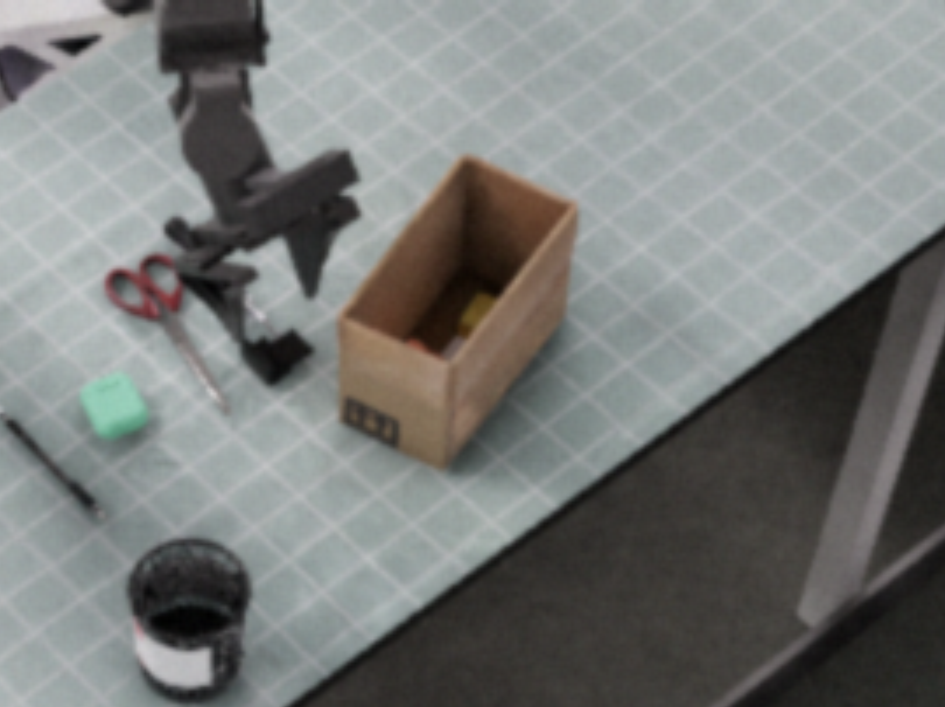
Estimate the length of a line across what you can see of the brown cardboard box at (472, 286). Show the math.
Physical size ≈ 23.6 cm
Edge pixels: (360, 432), (548, 189)
Apparent size = √((548 - 360)² + (432 - 189)²) = 307 px
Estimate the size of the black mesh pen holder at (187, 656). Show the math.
Physical size ≈ 12.2 cm
Edge pixels: (189, 539), (189, 703)
Apparent size = 703 - 539 = 164 px
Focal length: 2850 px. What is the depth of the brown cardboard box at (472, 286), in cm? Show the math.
Distance = focal length × physical size / apparent size = 2850 × 23.6 / 307 = 219.1 cm
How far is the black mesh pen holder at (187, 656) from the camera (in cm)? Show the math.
Distance = focal length × physical size / apparent size = 2850 × 12.2 / 164 = 212.0 cm
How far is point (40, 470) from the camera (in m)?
2.232
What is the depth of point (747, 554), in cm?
306.4
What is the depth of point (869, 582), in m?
3.040
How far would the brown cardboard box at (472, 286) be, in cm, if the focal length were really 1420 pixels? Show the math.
Distance = focal length × physical size / apparent size = 1420 × 23.6 / 307 = 109.2 cm
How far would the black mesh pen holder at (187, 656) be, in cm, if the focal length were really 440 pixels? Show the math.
Distance = focal length × physical size / apparent size = 440 × 12.2 / 164 = 32.7 cm
